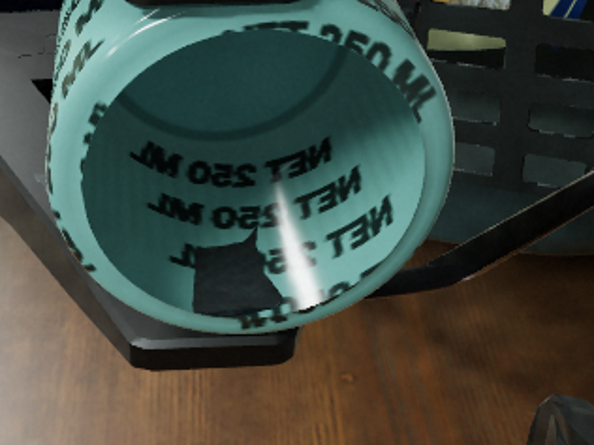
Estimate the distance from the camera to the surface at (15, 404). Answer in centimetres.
45 centimetres
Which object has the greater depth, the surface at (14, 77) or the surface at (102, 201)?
The surface at (14, 77)
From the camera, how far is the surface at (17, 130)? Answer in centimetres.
15 centimetres
